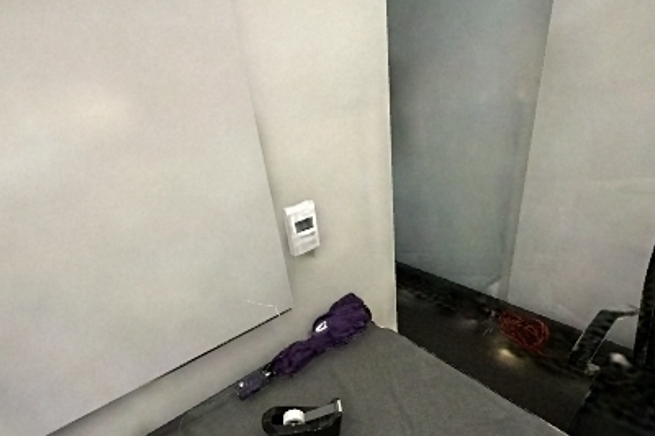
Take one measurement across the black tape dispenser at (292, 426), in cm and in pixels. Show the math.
Real size ~ 14.7 cm
Edge pixels: (265, 431), (342, 419)
Size in the image = sqrt((342 - 265)**2 + (431 - 419)**2) = 78 px
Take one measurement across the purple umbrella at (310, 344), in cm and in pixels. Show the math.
Real size ~ 42.3 cm
Edge pixels: (239, 396), (366, 305)
Size in the image = sqrt((366 - 239)**2 + (396 - 305)**2) = 156 px
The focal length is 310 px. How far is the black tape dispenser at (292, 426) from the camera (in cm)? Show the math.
Distance from the camera = focal length * real size / size in the image = 310 * 14.7 / 78 = 58.4 cm
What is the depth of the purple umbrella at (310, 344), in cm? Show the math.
Distance from the camera = focal length * real size / size in the image = 310 * 42.3 / 156 = 84.1 cm
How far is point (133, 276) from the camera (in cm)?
57.2
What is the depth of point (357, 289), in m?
0.956
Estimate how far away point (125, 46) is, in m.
0.473
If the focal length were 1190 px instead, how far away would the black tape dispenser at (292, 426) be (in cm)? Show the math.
Distance from the camera = focal length * real size / size in the image = 1190 * 14.7 / 78 = 224.3 cm
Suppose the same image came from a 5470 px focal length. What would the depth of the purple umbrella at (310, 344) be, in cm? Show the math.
Distance from the camera = focal length * real size / size in the image = 5470 * 42.3 / 156 = 1483.2 cm
